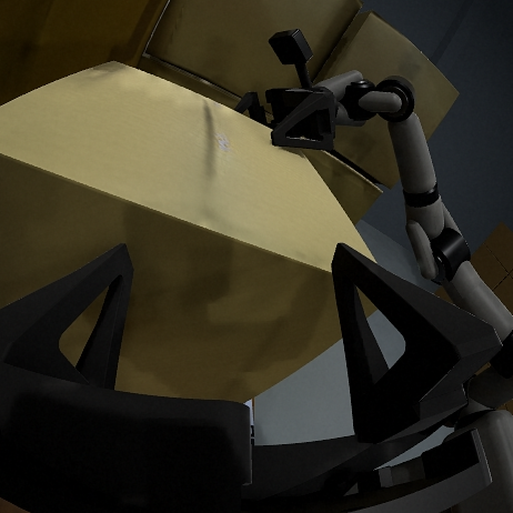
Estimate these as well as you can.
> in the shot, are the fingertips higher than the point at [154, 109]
No.
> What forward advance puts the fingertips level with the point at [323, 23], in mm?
394
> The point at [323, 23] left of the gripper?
No.
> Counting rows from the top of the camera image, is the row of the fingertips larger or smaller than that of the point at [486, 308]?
Smaller.
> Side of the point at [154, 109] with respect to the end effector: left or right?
left
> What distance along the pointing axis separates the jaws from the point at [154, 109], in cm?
11.7
